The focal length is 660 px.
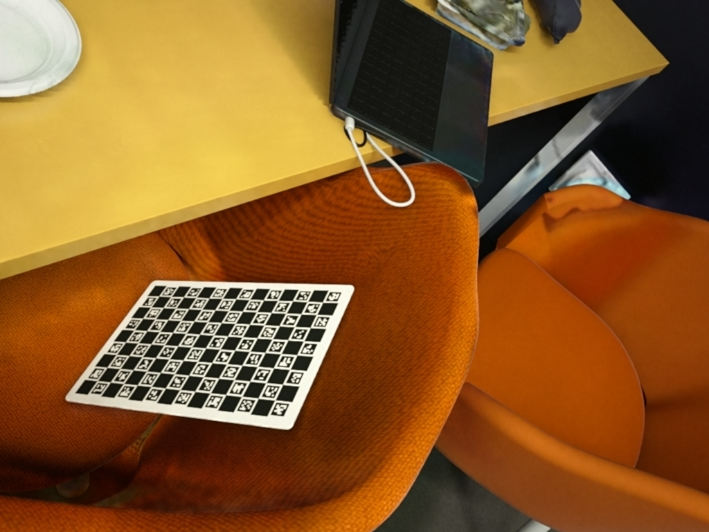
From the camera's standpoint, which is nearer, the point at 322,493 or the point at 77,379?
the point at 322,493

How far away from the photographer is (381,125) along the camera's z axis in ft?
2.57

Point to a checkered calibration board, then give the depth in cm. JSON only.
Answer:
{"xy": [268, 379], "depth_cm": 69.4}

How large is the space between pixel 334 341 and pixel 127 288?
33.2 cm

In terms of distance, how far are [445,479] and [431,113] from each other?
3.022 ft

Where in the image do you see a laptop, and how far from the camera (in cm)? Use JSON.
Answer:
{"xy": [392, 61], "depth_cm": 86.4}

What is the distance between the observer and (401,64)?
34.18 inches

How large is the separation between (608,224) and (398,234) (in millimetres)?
655

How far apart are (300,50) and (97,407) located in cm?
49.2

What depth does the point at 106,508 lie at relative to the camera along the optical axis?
1.736 ft

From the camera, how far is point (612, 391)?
118.7 centimetres

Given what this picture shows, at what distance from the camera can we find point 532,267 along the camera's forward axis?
127.6cm

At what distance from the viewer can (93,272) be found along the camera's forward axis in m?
0.86

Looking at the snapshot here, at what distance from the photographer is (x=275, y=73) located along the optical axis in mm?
769

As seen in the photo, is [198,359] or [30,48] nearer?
[30,48]

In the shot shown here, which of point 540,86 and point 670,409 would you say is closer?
point 540,86

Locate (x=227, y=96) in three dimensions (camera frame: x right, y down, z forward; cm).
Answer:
(-13.7, -18.3, 71.4)

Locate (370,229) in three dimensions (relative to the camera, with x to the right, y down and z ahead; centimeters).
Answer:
(1.9, -4.3, 78.1)

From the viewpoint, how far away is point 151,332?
811 millimetres
